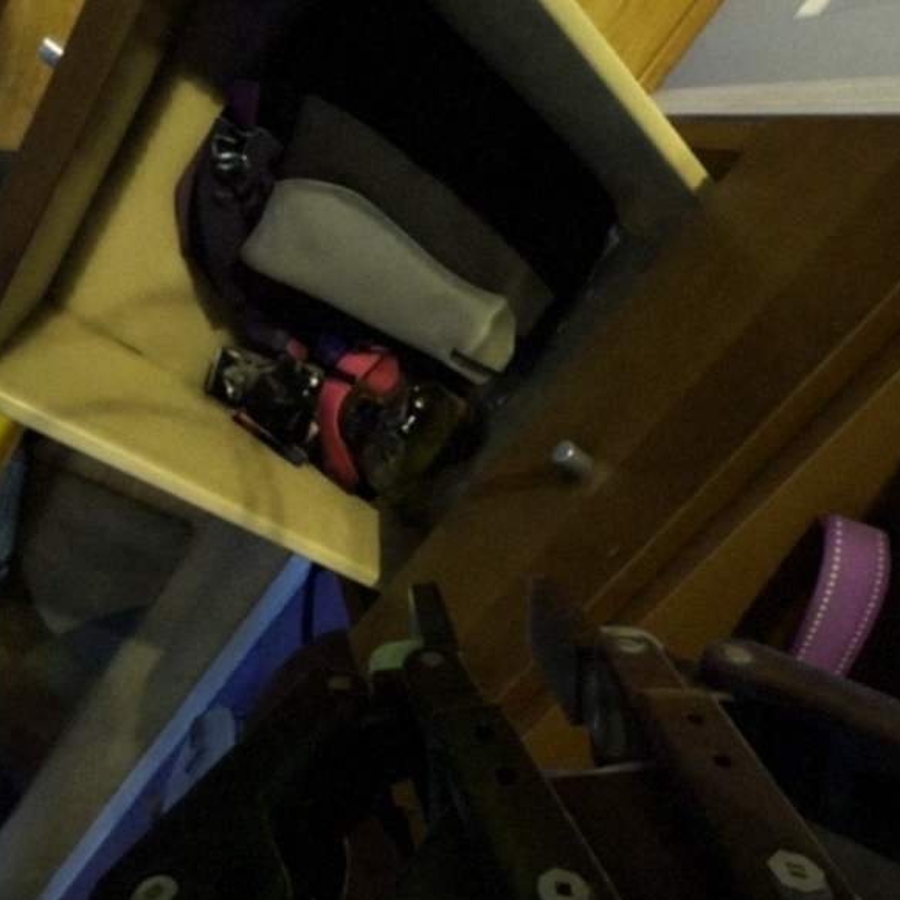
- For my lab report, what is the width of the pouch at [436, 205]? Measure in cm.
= 22.6
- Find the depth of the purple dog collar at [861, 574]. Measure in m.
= 0.238
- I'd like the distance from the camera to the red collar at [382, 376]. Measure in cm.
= 44.2
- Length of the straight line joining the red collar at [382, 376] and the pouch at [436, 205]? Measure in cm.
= 11.2
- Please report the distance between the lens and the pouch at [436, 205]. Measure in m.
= 0.388
